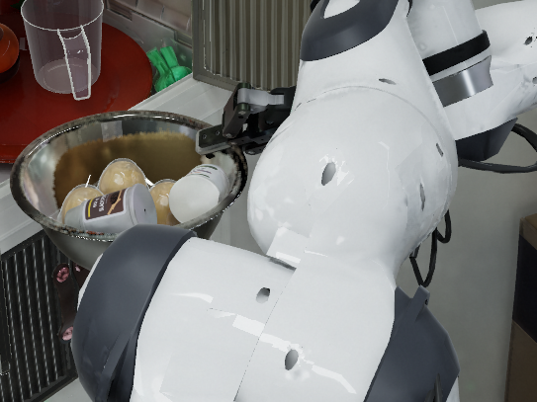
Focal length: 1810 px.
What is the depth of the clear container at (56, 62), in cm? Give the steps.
Real size ≈ 7.3 cm
Edge pixels: (26, 37), (100, 41)
Size in pixels = √((100 - 26)² + (41 - 37)²) = 74 px
Depth = focal length × real size / size in pixels = 1810 × 7.3 / 74 = 178.6 cm
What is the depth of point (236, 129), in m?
1.500
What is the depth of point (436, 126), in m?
1.069
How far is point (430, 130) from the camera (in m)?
1.059
